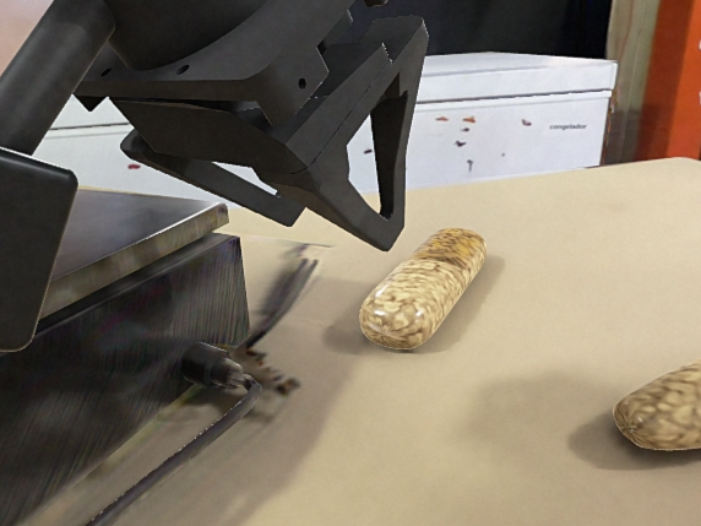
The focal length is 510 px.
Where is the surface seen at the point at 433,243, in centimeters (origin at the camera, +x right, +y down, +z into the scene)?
(6.4, -1.6, 40.0)

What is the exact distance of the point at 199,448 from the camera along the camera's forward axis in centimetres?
21.3

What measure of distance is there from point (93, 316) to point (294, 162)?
0.463ft

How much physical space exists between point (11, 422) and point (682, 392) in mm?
278

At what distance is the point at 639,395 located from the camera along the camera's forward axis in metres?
0.24

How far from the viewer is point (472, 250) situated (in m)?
0.40

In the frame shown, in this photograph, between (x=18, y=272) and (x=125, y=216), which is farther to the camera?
(x=125, y=216)

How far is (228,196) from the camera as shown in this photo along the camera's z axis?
0.655 ft

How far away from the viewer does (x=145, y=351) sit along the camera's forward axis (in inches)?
9.66

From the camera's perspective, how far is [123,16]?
11.9 cm

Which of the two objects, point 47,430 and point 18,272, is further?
point 47,430

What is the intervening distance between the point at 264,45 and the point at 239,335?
229 mm

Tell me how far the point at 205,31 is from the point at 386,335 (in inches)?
8.89

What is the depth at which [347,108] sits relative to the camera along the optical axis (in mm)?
131

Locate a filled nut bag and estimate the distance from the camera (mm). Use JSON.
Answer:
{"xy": [438, 274], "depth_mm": 353}

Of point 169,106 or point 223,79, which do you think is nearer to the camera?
point 223,79

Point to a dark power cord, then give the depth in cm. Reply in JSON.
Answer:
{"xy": [143, 487], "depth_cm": 19.4}

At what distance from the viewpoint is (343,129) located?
13.1 cm

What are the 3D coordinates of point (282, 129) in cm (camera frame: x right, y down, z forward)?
(-1.6, -3.2, 12.1)
